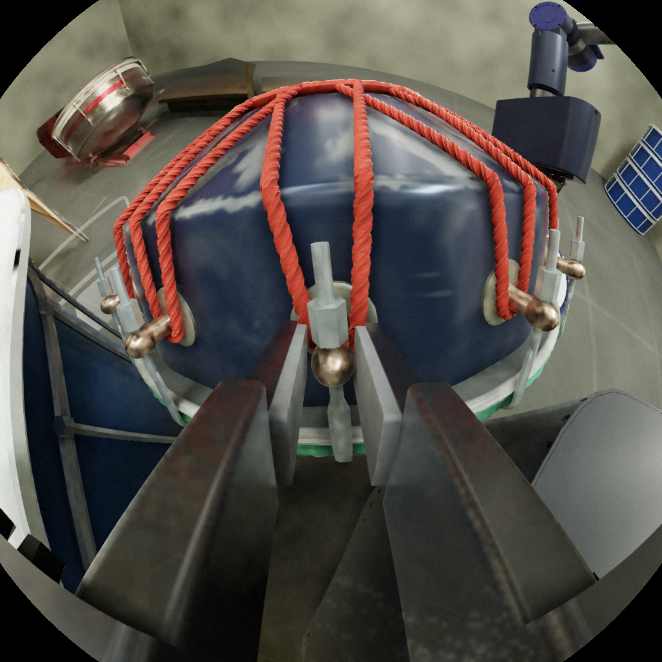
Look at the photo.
> Point column 491, row 126 further away than point column 409, row 150?
A) No
B) Yes
B) Yes
> Estimate how far from the lens point column 501, row 368 is.
A) 13 cm
B) 22 cm
C) 61 cm
D) 36 cm
A) 13 cm
> What's the camera's distance to point column 392, row 219?
A) 8 cm
B) 13 cm
A) 8 cm
